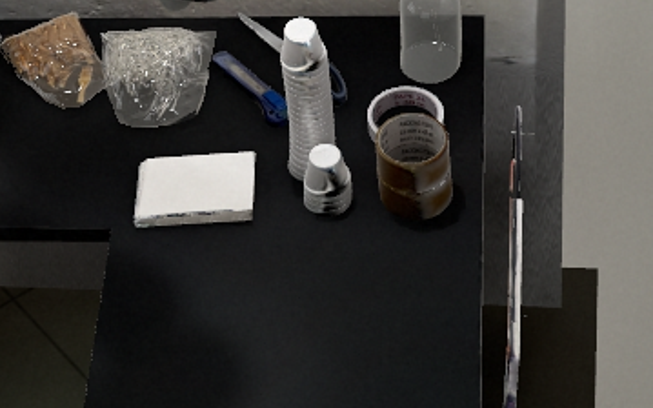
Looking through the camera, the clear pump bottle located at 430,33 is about 3.53 meters away.
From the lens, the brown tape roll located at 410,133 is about 3.46 meters away.
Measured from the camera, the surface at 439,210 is 3.45 meters away.
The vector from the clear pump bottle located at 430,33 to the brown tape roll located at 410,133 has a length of 0.14 meters.
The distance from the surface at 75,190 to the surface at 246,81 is 0.26 meters.
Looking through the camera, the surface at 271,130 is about 3.56 meters away.
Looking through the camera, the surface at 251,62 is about 3.63 meters away.
